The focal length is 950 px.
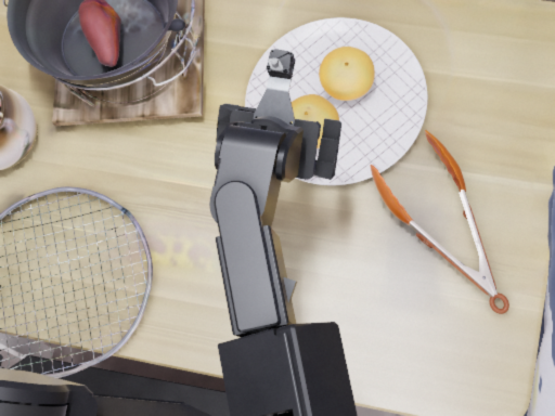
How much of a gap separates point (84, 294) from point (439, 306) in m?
0.472

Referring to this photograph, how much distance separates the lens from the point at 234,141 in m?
0.970

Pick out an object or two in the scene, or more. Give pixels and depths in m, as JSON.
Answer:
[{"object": "round wire grill", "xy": [104, 356], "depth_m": 1.242}, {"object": "orange", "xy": [349, 80], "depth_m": 1.272}, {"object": "sweet potato", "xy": [100, 30], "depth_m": 1.281}]

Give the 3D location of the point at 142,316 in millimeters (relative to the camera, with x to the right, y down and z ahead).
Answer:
(-179, 144, 1263)

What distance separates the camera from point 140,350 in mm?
1248

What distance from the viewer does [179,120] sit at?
53.21 inches

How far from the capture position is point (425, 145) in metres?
1.290

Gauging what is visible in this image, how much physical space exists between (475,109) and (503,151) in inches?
2.78

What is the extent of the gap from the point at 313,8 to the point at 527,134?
1.174 feet

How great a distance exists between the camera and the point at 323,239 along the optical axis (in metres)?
1.265

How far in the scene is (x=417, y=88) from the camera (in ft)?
4.298

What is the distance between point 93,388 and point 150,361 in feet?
1.771

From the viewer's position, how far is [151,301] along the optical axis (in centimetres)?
126.8

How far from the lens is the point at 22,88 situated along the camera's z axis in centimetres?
140.3

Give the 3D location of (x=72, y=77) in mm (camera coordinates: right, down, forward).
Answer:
(-262, -166, 1213)

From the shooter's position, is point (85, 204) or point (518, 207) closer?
point (518, 207)

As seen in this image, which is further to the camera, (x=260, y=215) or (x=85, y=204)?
(x=85, y=204)

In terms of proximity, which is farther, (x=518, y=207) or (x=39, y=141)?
(x=39, y=141)
